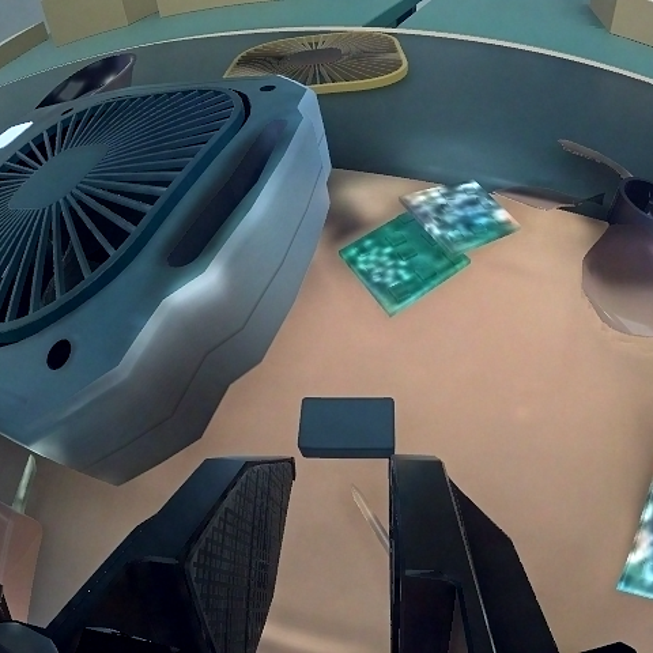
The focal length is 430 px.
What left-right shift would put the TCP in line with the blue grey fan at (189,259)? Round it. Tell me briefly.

About 2 inches left, I think.

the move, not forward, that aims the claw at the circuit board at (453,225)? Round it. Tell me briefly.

1 inch right and 2 inches up, then it's aligned.

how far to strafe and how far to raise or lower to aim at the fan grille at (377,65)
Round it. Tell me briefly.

0 inches right and 8 inches up should do it.

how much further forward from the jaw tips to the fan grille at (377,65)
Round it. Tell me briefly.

Approximately 9 inches.

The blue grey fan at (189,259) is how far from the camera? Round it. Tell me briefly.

Around 5 inches.

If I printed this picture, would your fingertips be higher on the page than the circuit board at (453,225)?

No.

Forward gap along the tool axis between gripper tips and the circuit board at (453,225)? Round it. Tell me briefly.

The circuit board at (453,225) is 4 inches ahead.

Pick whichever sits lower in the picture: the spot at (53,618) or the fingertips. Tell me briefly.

The spot at (53,618) is lower in the picture.

